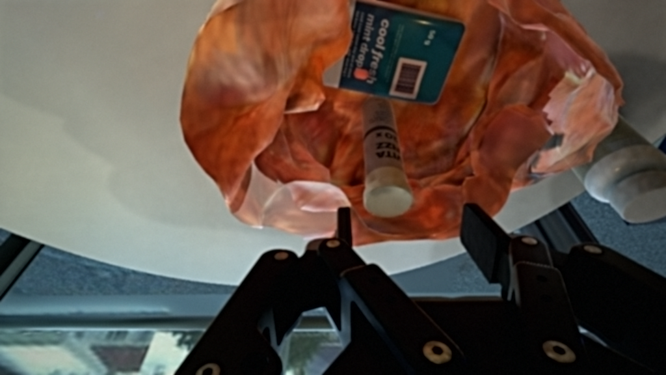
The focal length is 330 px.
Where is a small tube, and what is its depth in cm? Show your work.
Location: (380, 130)
Opposite edges: (363, 137), (397, 133)
Size in pixels = sqrt((397 - 363)^2 + (137 - 133)^2) = 34 px
Actual size: about 2.7 cm
Distance from the camera = focal length * actual size / size in pixels = 330 * 2.7 / 34 = 26.2 cm
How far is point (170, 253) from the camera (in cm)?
47.1
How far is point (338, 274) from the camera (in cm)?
10.3
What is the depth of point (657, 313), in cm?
9.0
